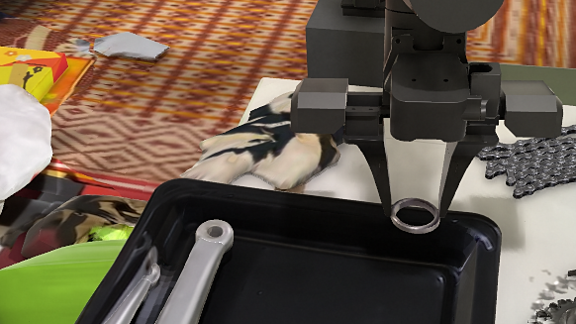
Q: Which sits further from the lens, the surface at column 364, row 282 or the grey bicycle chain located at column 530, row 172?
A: The grey bicycle chain located at column 530, row 172
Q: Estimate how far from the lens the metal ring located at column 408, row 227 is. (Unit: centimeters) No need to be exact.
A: About 57cm
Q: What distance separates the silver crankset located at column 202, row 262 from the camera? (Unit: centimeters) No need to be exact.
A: About 61cm
